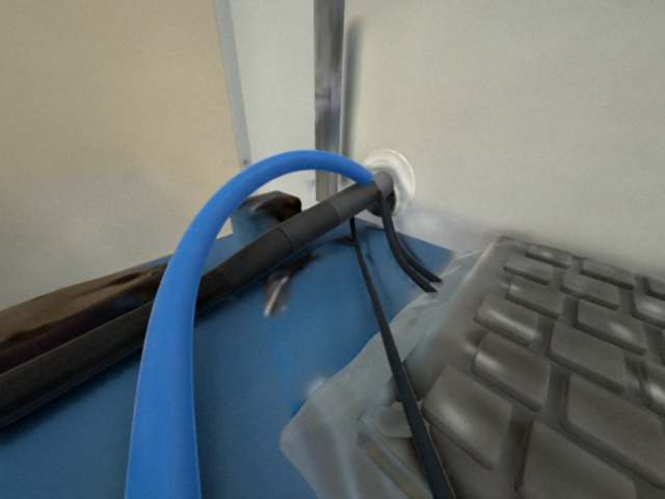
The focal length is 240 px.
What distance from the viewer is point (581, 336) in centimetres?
7.1

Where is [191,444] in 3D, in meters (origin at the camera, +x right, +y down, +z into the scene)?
(-0.026, 0.036, 0.044)

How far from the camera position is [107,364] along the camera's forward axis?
7.4 centimetres

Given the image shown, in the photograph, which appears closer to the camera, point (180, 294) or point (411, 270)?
point (180, 294)

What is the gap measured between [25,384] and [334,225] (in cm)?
12.1

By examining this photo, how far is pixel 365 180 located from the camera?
0.146 m

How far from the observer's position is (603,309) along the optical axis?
80mm

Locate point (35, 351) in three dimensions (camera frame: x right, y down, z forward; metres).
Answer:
(-0.096, 0.033, 0.077)

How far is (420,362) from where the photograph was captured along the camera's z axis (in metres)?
0.067

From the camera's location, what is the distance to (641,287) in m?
0.093

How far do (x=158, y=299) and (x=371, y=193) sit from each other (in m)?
0.120

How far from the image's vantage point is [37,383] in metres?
0.063

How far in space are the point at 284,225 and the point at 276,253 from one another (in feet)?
0.054

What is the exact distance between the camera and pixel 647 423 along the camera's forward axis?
5.1 cm

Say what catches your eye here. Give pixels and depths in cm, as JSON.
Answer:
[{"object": "blue air hose", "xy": [161, 444], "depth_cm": 4.1}]

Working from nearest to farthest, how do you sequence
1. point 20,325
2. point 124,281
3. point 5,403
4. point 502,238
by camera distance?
point 5,403 → point 20,325 → point 124,281 → point 502,238

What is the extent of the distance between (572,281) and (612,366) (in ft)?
0.132

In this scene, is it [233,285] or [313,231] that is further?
[313,231]
